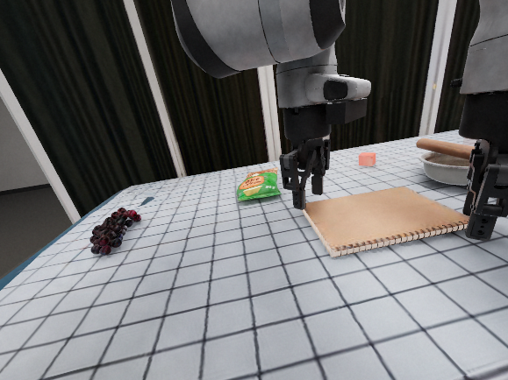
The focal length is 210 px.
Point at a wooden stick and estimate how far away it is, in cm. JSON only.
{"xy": [432, 145], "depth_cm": 47.5}
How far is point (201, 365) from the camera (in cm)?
18.1
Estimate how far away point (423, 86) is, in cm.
96.2
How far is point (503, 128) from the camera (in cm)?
21.3
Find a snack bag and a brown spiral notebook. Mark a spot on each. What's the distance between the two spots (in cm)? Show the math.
Snack bag: pixel (248, 186), depth ≈ 50.3 cm
Brown spiral notebook: pixel (388, 228), depth ≈ 30.4 cm
Gap in the image plane ≈ 22.9 cm
Depth gap = 50.3 - 30.4 = 19.9 cm
Total distance = √(gap in the image plane² + depth gap²) = √(22.9² + 19.9²) = 30.3 cm
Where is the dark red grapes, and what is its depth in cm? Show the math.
Pixel: (117, 225)
Opposite edges: (90, 250), (136, 213)
Apparent size = √((136 - 90)² + (250 - 213)²) = 59 px
Physical size ≈ 11.0 cm
Distance = focal length × physical size / apparent size = 210 × 11.0 / 59 = 39.2 cm
